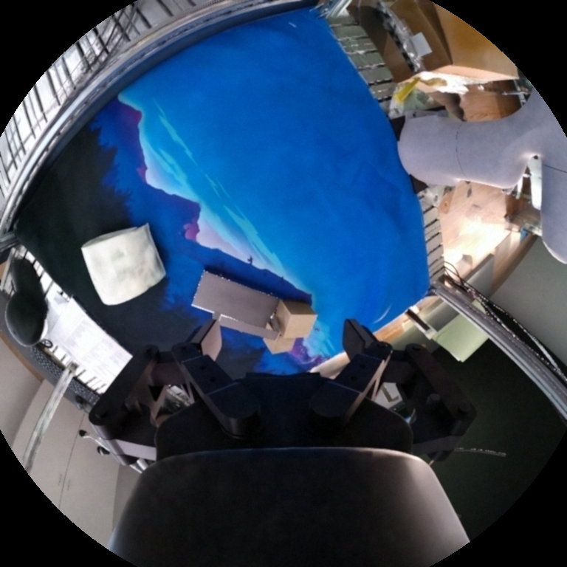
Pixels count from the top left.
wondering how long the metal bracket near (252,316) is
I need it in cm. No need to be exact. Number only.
18

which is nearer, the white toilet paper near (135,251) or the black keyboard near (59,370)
white toilet paper

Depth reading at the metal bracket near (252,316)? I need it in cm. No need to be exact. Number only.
47

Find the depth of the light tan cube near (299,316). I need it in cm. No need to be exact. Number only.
42

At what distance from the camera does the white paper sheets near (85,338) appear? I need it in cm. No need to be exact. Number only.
41

